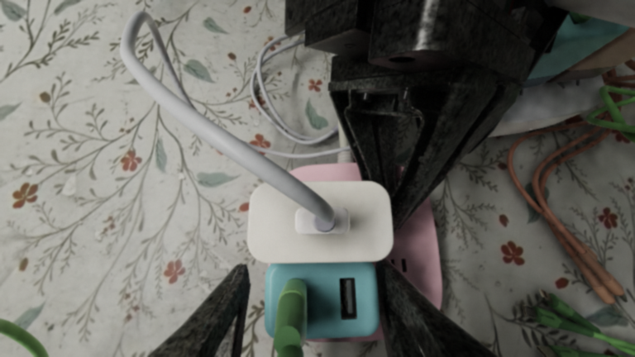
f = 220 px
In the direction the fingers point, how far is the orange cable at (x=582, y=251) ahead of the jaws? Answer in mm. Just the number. 26
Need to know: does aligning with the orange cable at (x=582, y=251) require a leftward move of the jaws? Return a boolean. false
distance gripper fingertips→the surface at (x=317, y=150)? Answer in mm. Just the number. 95
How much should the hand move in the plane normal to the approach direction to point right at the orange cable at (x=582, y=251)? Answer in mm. right by 181, down by 28
